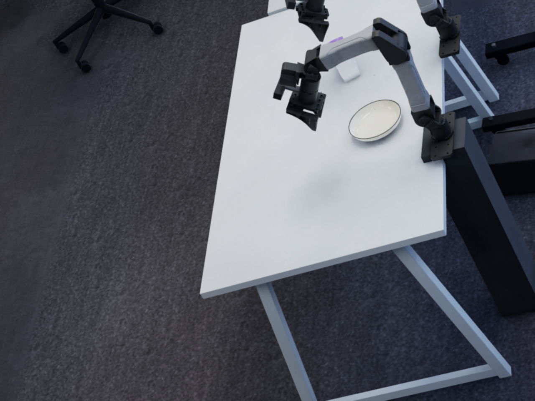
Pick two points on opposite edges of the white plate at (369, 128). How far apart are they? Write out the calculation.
True size ≈ 18.0 cm
Opposite edges: (350, 133), (400, 108)
Size in the image = sqrt((400 - 350)^2 + (133 - 108)^2) = 56 px
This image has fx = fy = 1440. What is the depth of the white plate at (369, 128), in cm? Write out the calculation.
Distance from the camera = focal length * true size / size in the image = 1440 * 18.0 / 56 = 462.9 cm
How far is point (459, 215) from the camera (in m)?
4.580
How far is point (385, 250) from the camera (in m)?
4.271
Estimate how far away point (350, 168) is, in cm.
458.3
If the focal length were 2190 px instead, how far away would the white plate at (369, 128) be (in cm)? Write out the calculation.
Distance from the camera = focal length * true size / size in the image = 2190 * 18.0 / 56 = 703.9 cm
